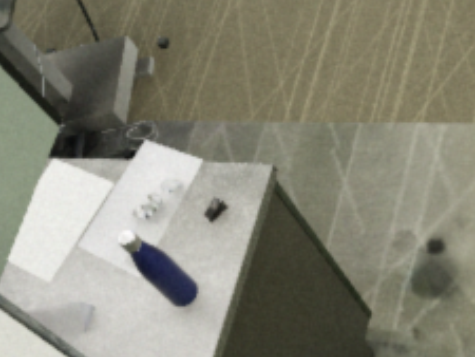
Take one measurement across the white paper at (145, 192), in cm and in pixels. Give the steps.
Real size ≈ 31.1 cm
Edge pixels: (109, 261), (170, 148)
Apparent size = √((170 − 109)² + (261 − 148)²) = 128 px
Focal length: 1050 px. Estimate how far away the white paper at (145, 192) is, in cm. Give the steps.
Distance from the camera = focal length × real size ÷ apparent size = 1050 × 31.1 ÷ 128 = 255.1 cm
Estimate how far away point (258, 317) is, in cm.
235.1
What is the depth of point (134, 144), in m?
3.753
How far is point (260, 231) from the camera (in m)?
2.324
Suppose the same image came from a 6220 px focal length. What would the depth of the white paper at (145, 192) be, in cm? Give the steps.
Distance from the camera = focal length × real size ÷ apparent size = 6220 × 31.1 ÷ 128 = 1511.3 cm
